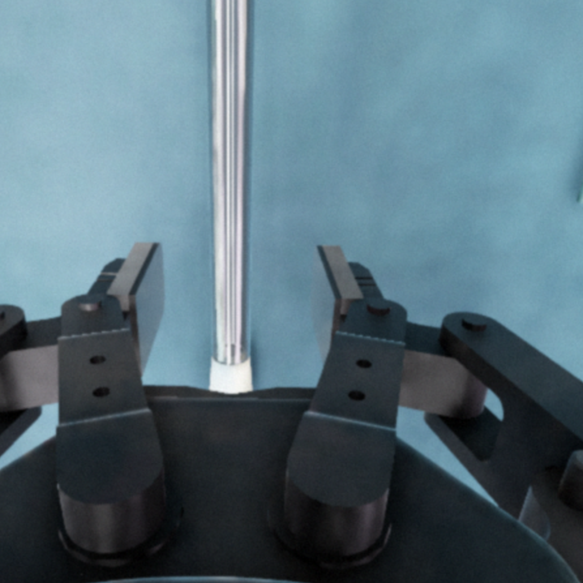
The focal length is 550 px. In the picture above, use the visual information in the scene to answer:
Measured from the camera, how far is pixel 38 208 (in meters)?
0.195

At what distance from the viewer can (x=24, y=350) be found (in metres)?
0.104

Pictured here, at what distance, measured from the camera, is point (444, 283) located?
221mm

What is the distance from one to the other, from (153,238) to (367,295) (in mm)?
100

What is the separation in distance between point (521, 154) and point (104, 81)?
145 mm

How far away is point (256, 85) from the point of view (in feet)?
0.604

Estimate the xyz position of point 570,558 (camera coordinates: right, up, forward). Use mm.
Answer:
(36, -34, 73)

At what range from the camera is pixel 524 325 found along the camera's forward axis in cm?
23.2

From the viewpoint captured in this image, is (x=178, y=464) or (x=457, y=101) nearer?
(x=178, y=464)

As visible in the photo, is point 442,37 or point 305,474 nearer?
point 305,474

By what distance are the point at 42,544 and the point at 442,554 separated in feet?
0.152

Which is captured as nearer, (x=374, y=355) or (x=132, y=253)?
(x=374, y=355)

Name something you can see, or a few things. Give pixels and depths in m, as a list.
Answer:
- stick [232, 261]: 0.193 m

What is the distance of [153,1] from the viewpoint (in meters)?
0.171

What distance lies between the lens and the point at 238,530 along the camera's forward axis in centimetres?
6.5

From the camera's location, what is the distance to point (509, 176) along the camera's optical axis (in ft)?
0.671

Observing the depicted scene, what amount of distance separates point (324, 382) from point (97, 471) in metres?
0.036

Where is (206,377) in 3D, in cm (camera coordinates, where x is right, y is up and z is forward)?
(-3.7, -3.7, 23.2)
